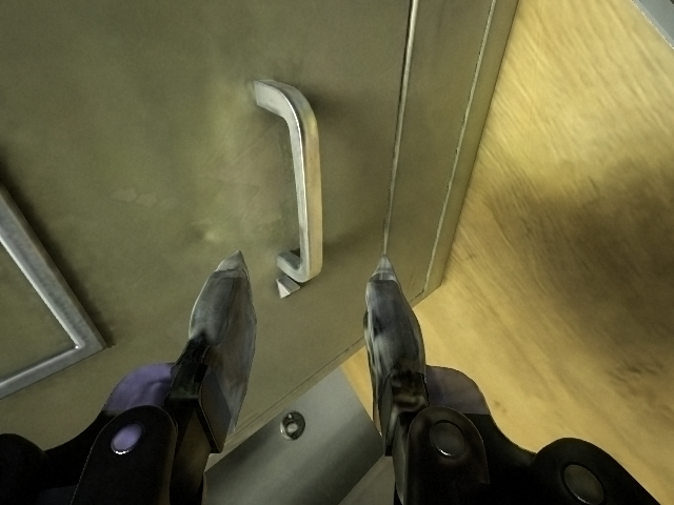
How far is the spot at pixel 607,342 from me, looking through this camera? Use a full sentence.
The distance between the lens and the spot at pixel 607,342 is 10.8 inches.
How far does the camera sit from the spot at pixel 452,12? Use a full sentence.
In this image, the depth of the spot at pixel 452,12 is roughly 7.4 inches.
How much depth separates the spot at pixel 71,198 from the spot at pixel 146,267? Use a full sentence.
Seen from the camera, the spot at pixel 146,267 lies further off than the spot at pixel 71,198 by about 1.1 inches.
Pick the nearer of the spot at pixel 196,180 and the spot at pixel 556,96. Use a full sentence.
Out of the spot at pixel 196,180 and the spot at pixel 556,96, closest to the camera is the spot at pixel 196,180.
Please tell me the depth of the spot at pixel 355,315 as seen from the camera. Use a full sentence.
From where the picture was taken, the spot at pixel 355,315 is about 10.7 inches away.
